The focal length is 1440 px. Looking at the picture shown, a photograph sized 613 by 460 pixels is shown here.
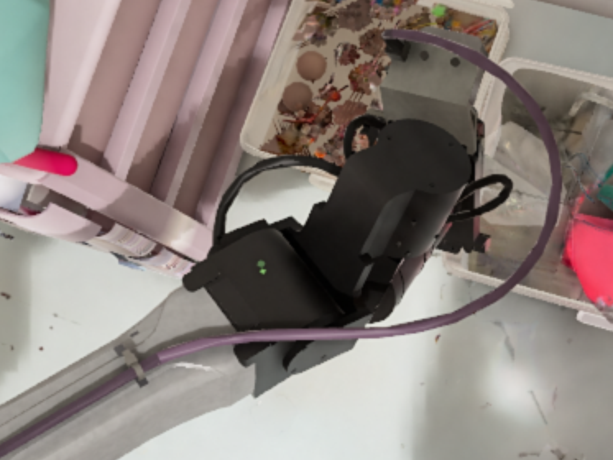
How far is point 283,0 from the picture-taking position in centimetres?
114.2

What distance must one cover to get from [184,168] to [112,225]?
0.312 feet

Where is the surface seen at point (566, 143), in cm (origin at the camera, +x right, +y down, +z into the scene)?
(18.3, -6.1, 100.5)

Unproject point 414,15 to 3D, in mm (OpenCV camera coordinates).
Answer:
(83, -164, 1096)

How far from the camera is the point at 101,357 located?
2.559 ft

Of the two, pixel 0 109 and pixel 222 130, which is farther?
pixel 222 130

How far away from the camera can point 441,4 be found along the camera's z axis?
3.587 feet

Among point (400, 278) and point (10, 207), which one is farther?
point (10, 207)

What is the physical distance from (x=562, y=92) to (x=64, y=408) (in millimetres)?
437

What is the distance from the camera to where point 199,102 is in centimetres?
105.9

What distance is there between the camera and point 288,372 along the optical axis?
0.813m

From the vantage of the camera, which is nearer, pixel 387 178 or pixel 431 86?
pixel 387 178

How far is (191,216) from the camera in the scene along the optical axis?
3.689ft

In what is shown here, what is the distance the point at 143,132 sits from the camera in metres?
1.029

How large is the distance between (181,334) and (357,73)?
0.380 metres

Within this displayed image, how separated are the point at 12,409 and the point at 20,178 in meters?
0.201

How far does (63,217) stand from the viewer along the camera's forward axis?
3.066 feet

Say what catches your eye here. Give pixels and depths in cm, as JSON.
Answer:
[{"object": "clear box", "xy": [600, 319], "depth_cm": 96.9}, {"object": "translucent packaging", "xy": [610, 128], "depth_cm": 99.2}]
